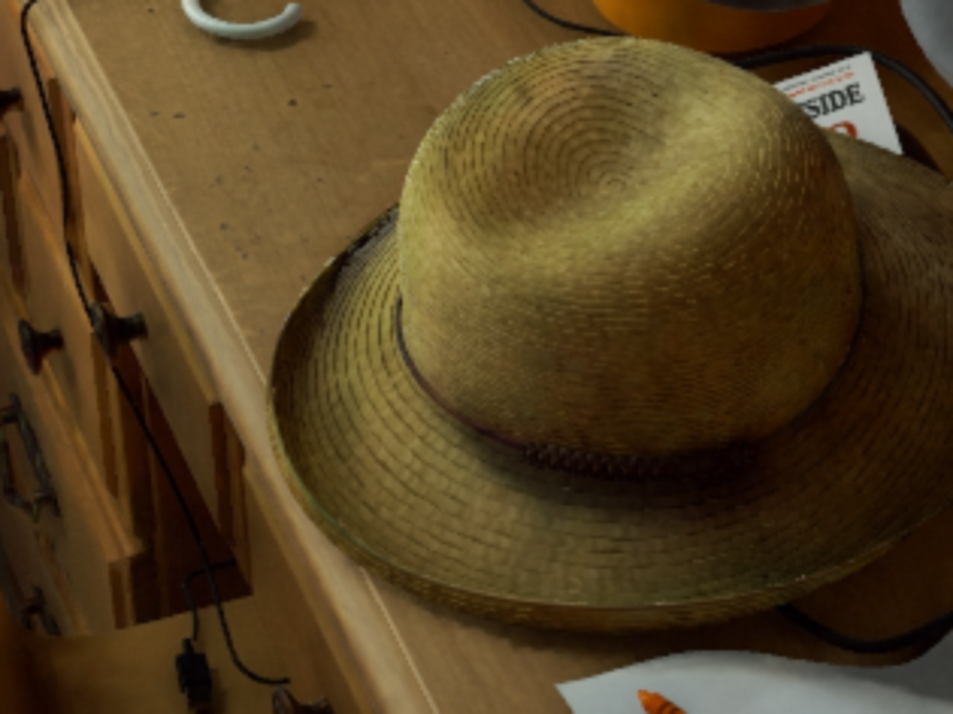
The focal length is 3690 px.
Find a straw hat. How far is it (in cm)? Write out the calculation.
Pixel: (540, 358)
Opposite edges: (517, 626), (796, 102)
Span in the image = √((796 - 517)² + (626 - 102)²) = 594 px
Actual span ≈ 22.3 cm
Distance = focal length · actual span / span in the image = 3690 · 22.3 / 594 = 138.5 cm
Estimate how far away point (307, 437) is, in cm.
145.3
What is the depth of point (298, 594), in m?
1.471
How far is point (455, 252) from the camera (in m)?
1.381
